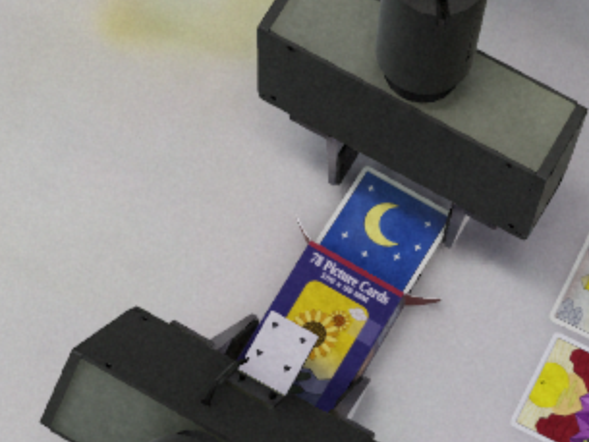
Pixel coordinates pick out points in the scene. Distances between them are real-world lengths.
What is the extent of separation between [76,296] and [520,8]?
0.993 feet

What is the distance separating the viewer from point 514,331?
1.191 metres

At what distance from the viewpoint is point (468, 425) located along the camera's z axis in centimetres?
117.7

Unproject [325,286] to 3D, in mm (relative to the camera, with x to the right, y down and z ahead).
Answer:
(17, 36, 1172)

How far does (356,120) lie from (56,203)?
0.751ft

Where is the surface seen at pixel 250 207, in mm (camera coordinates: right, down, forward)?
(-25, -8, 1215)

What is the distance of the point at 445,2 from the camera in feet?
3.141

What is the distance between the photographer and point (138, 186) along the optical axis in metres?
1.221

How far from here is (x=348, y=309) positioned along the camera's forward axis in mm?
1168

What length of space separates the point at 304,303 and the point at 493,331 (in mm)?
108

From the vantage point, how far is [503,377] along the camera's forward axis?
1.184m

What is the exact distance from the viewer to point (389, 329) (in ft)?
3.891

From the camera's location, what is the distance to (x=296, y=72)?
1.053 metres

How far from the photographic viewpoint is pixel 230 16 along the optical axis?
1.248 meters

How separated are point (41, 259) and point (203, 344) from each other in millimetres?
159

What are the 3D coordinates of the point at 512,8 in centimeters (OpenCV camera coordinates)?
(12.5, -12.2, 124.4)
